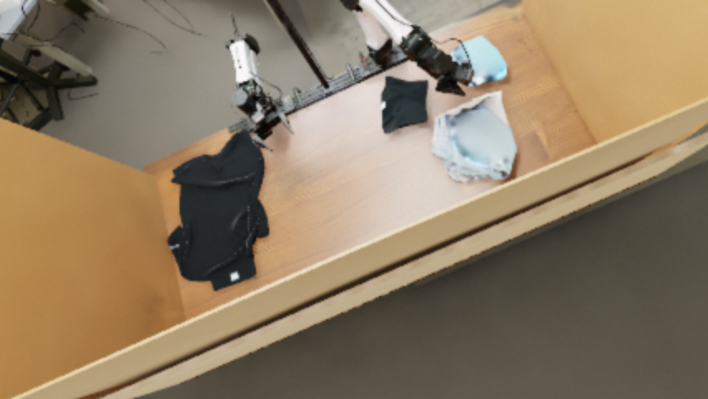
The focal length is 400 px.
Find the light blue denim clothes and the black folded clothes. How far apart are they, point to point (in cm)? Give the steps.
Light blue denim clothes: pixel (461, 135), depth ~ 137.7 cm
Black folded clothes: pixel (403, 98), depth ~ 149.9 cm
Difference in the image plane ~ 24.3 cm
Depth difference = 149.9 - 137.7 = 12.2 cm
Distance = sqrt(difference in the image plane**2 + depth difference**2) = sqrt(24.3**2 + 12.2**2) = 27.2 cm
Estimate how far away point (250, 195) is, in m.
1.53
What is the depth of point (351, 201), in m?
1.46
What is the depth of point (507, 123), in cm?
141.6
